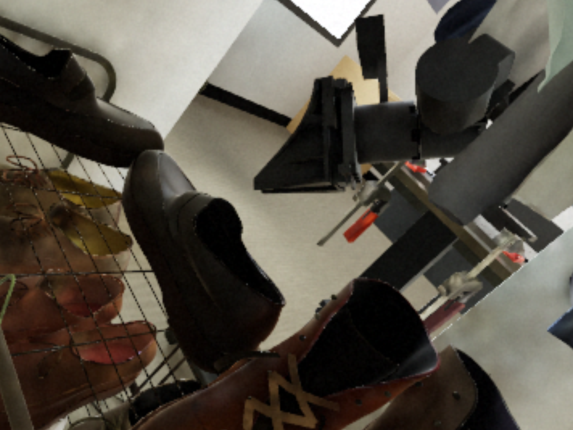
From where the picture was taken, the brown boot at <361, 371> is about 363 mm away.
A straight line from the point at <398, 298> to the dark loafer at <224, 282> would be 159 mm long.
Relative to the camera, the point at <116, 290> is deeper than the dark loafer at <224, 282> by 212 mm.
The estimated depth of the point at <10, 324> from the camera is 500 mm.
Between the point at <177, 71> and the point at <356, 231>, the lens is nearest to the point at <177, 71>.
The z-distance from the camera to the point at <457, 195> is 405 mm.
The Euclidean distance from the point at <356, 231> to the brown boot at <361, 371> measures 567 mm.
